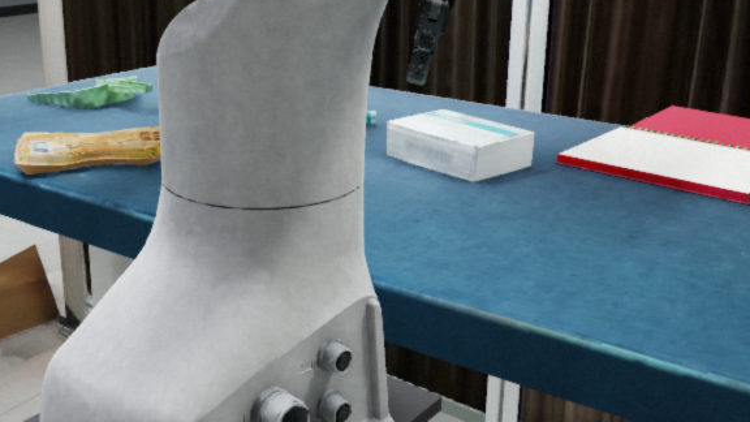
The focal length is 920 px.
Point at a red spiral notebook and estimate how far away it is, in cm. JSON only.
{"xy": [699, 143], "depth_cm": 106.9}
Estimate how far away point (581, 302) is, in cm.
68.1
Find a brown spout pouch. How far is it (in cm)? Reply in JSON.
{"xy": [145, 153], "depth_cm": 98.8}
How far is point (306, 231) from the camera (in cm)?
45.9
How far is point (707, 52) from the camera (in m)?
1.417
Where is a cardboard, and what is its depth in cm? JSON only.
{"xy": [7, 292], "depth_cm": 237.9}
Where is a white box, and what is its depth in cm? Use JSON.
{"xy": [512, 151], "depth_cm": 97.9}
